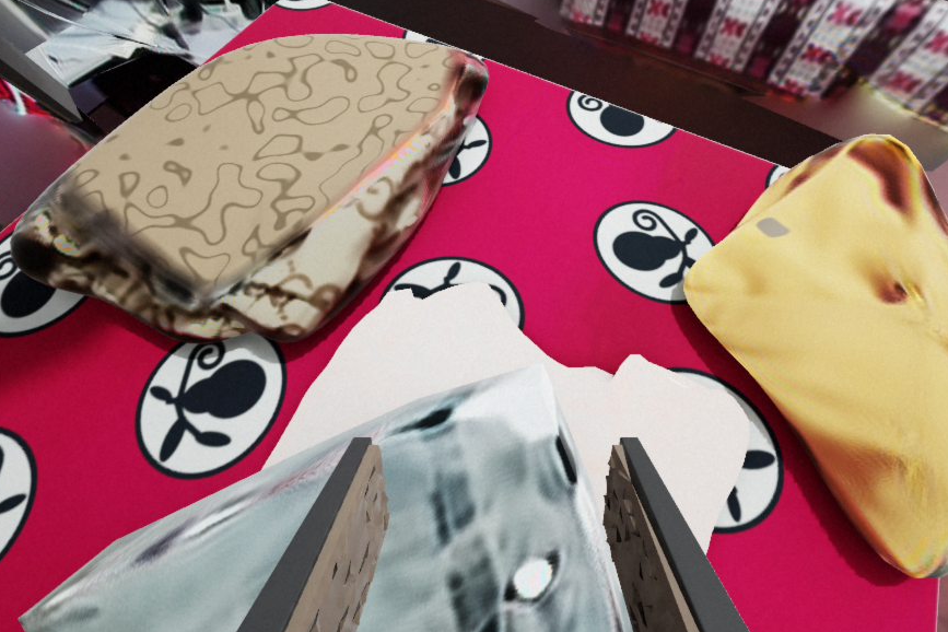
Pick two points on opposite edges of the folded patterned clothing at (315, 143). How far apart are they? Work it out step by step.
True span ~ 37.5 cm
Opposite edges: (122, 310), (433, 43)
Span in the image = sqrt((433 - 122)**2 + (310 - 43)**2) = 410 px
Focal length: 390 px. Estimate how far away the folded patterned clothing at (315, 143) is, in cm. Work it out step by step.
Depth = focal length * true span / span in the image = 390 * 37.5 / 410 = 35.7 cm
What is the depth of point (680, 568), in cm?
6.1
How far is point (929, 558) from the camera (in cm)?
23.5
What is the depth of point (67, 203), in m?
0.32
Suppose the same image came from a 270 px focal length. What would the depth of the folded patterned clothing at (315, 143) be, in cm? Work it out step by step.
Depth = focal length * true span / span in the image = 270 * 37.5 / 410 = 24.7 cm
